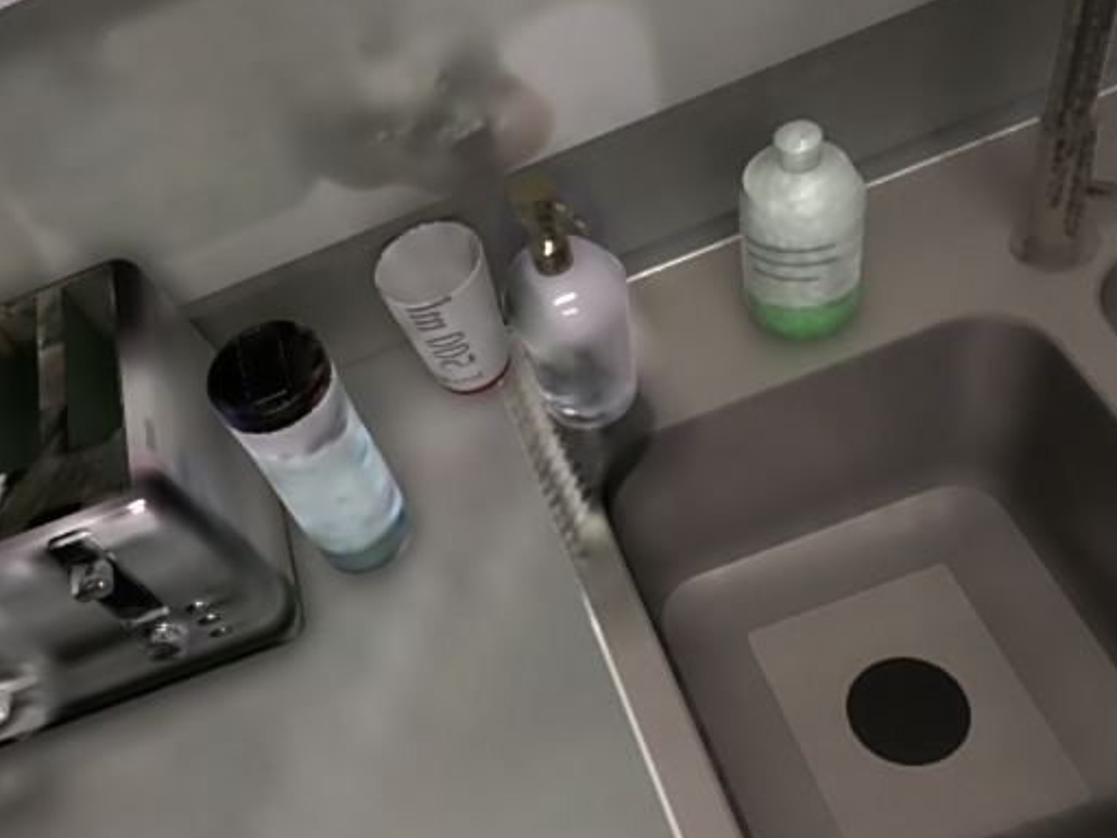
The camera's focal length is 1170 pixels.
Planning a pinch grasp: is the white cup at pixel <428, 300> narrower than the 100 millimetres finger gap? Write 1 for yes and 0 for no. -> 1
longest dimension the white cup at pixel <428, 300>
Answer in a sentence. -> Measured along its longest side, the white cup at pixel <428, 300> is about 124 millimetres.
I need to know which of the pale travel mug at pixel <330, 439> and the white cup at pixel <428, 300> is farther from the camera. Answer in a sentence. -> From the camera's viewpoint, the farther of the pale travel mug at pixel <330, 439> and the white cup at pixel <428, 300> is the white cup.
